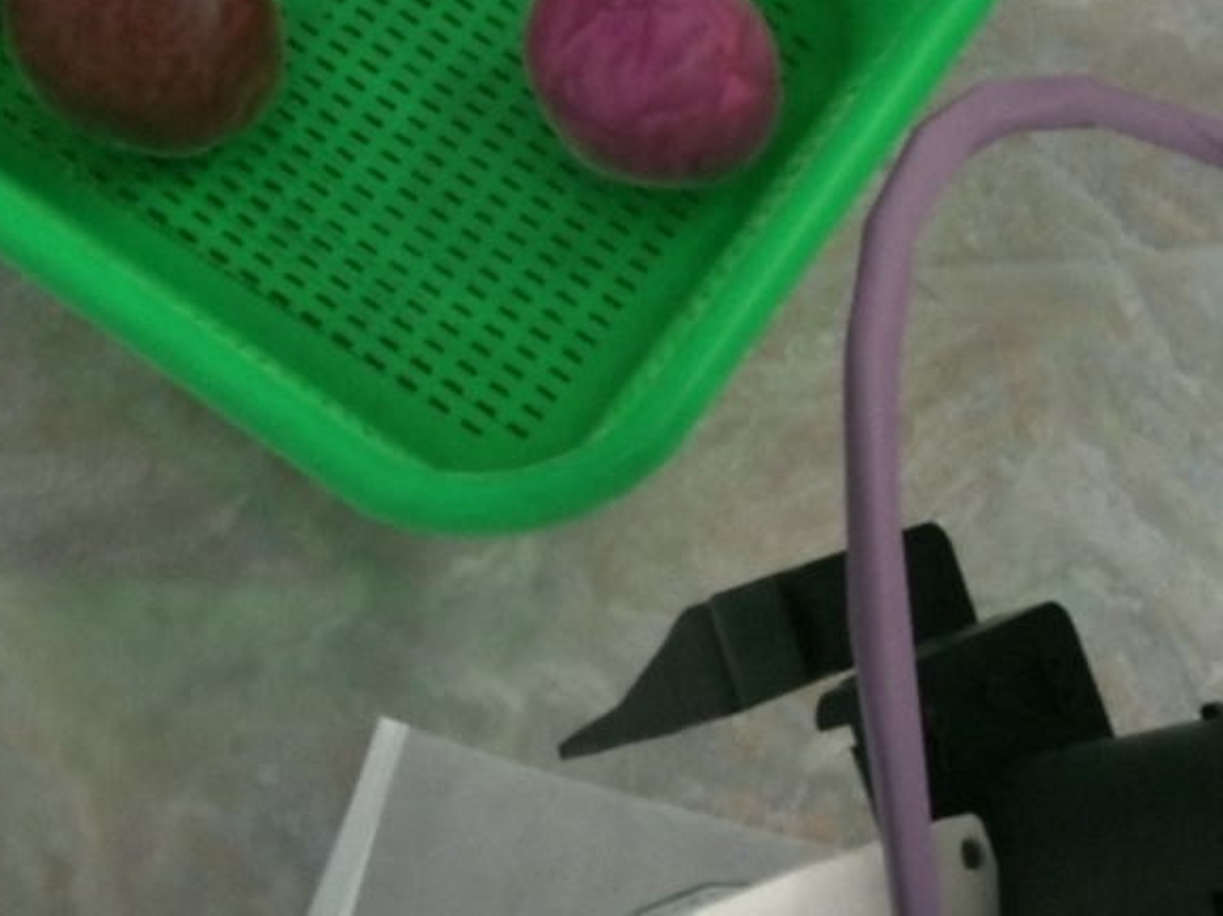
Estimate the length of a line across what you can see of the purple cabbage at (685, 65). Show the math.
True size: about 7.4 cm
Edge pixels: (524, 65), (780, 65)
Size in pixels = 780 - 524 = 256 px
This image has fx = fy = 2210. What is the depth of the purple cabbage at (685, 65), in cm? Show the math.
Depth = focal length * true size / size in pixels = 2210 * 7.4 / 256 = 63.9 cm
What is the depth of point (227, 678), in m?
0.632
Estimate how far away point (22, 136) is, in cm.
68.6
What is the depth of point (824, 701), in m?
0.370
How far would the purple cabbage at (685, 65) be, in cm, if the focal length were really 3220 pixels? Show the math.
Depth = focal length * true size / size in pixels = 3220 * 7.4 / 256 = 93.1 cm
